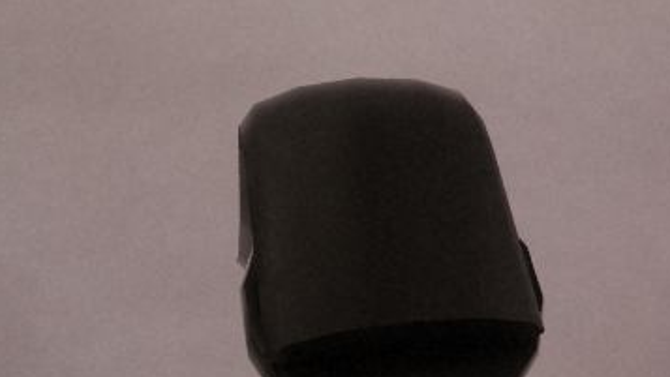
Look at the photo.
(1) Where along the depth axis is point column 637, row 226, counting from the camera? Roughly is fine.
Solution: 38 cm.
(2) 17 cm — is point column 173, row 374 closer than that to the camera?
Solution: No.
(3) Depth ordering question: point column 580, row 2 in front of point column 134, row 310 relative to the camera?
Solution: Yes.
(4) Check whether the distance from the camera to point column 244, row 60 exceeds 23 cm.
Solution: Yes.
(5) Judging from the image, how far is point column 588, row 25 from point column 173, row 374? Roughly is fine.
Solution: 21 cm.
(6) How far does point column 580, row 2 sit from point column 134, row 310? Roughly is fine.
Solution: 21 cm.
